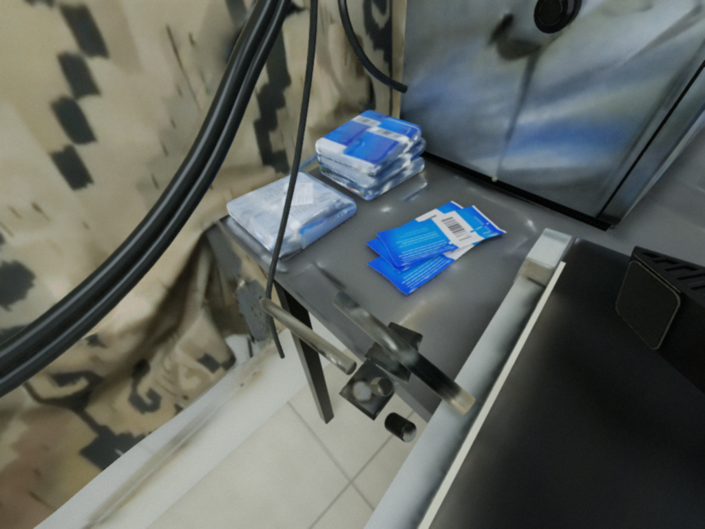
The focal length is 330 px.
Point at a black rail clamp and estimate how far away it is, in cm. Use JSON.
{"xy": [376, 383], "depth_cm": 15.1}
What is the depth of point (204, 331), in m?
0.516
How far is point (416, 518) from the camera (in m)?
0.138
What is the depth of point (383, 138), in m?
0.402
